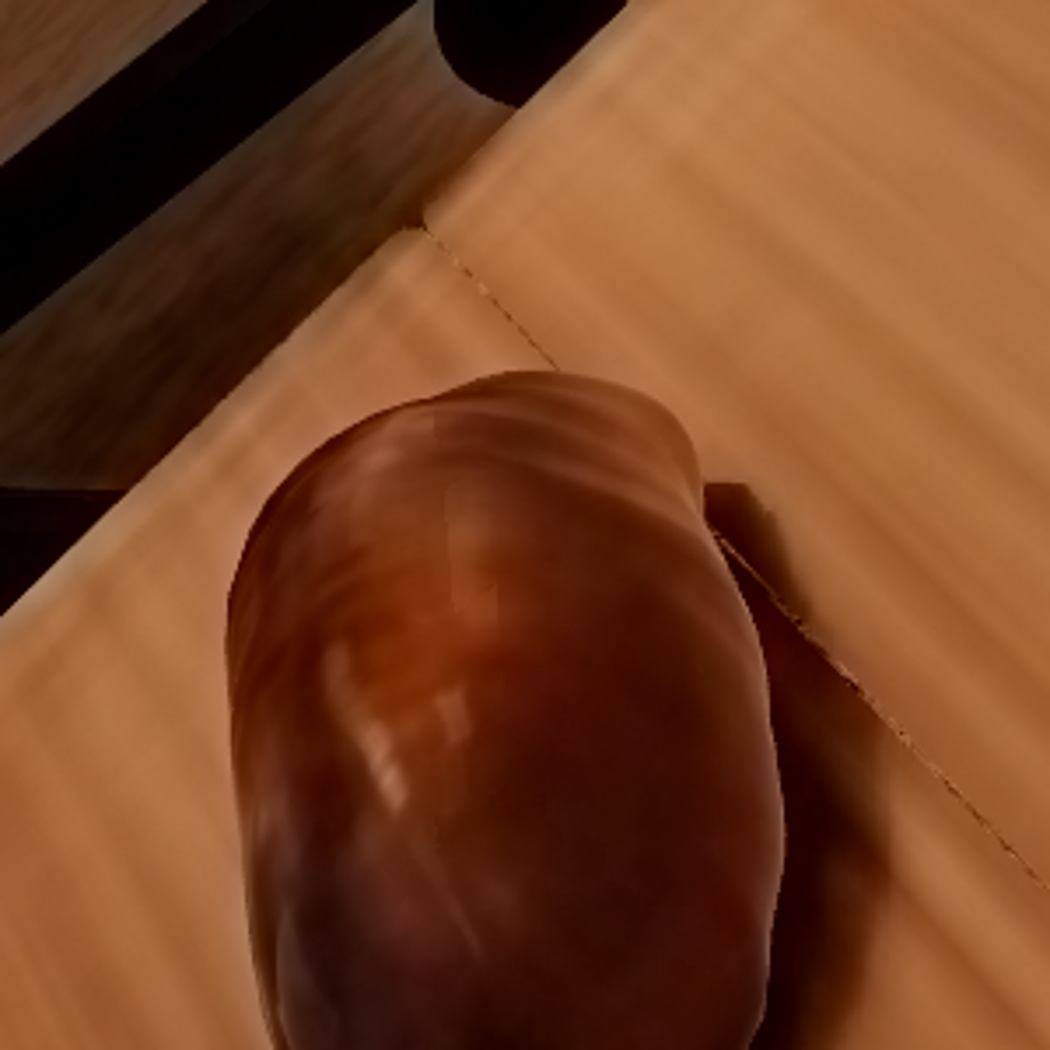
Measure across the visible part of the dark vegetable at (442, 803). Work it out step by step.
Actual span ≈ 4.5 cm
Edge pixels: (238, 830), (776, 761)
Apparent span = √((776 - 238)² + (830 - 761)²) = 542 px
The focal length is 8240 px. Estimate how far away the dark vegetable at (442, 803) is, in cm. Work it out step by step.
Distance = focal length × actual span / apparent span = 8240 × 4.5 / 542 = 68.4 cm
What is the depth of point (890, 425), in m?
0.76
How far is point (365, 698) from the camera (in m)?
0.67
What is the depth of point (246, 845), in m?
0.69
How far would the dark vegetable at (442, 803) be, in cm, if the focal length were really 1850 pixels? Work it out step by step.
Distance = focal length × actual span / apparent span = 1850 × 4.5 / 542 = 15.4 cm
